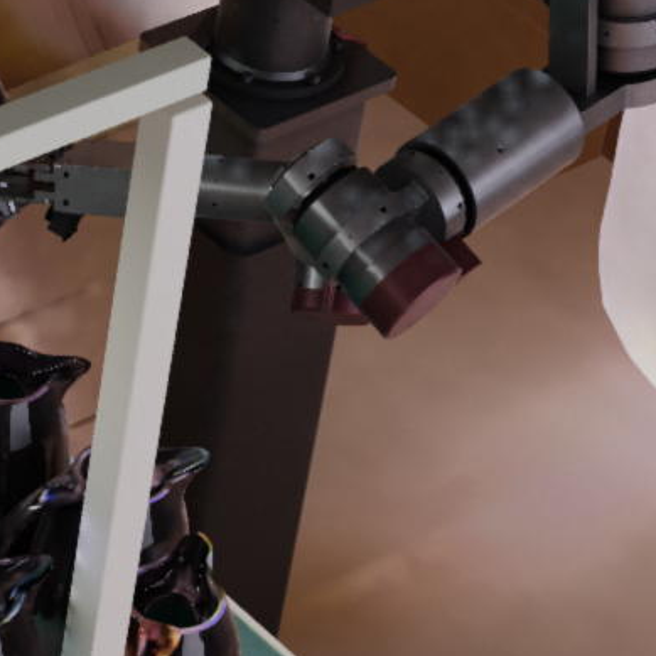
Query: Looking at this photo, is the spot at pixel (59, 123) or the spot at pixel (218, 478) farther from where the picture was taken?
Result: The spot at pixel (218, 478).
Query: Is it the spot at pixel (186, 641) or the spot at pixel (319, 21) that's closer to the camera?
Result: The spot at pixel (186, 641).
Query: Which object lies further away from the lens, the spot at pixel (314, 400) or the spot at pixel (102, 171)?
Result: The spot at pixel (314, 400).
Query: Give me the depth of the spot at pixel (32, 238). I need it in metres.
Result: 3.65 meters.
